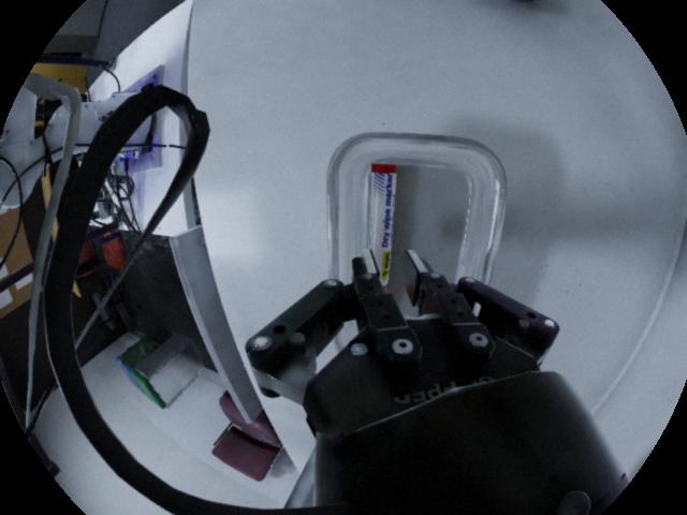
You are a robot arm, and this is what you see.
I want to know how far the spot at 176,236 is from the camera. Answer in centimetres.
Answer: 39.9 centimetres
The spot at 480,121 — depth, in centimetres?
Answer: 14.8 centimetres
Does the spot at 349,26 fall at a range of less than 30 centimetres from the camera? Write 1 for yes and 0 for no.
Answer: 1
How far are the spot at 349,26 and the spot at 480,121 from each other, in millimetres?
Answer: 131 millimetres
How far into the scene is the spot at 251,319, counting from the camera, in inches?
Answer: 11.8 inches
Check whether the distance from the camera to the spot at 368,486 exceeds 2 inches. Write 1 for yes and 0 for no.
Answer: 0
